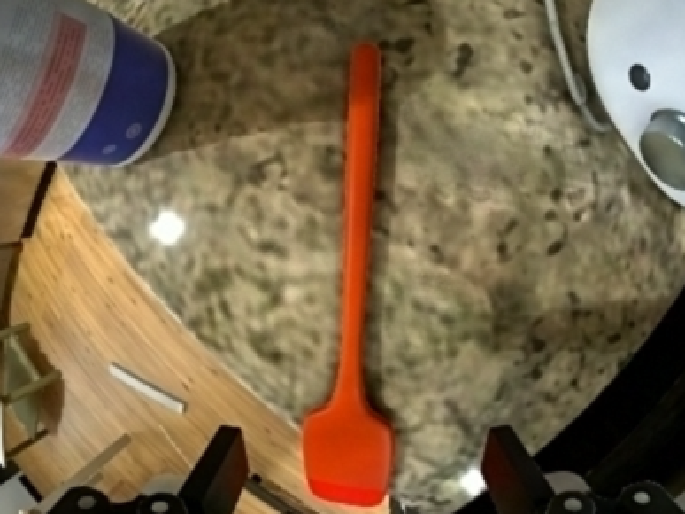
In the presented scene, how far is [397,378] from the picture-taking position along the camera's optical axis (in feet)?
0.707

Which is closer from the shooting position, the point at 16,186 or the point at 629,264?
the point at 629,264

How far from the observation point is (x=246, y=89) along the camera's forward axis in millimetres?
207

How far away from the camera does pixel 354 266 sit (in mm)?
195

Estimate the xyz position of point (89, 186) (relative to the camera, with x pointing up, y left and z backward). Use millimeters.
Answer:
(60, 222, -242)

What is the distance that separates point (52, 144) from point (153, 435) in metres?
1.724

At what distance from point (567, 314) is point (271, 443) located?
1.341 metres

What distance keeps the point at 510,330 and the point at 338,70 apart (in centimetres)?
19.8

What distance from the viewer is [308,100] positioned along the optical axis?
7.92 inches

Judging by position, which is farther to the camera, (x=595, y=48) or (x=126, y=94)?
(x=126, y=94)

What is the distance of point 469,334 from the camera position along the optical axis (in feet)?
0.668

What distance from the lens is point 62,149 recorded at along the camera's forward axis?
15.4cm

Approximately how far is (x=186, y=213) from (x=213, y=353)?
0.103 metres

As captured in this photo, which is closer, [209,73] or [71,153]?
[71,153]

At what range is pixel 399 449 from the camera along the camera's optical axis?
223 mm

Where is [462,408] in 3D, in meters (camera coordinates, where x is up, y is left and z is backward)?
(-0.104, -0.081, -0.211)

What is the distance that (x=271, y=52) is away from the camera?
0.658 feet
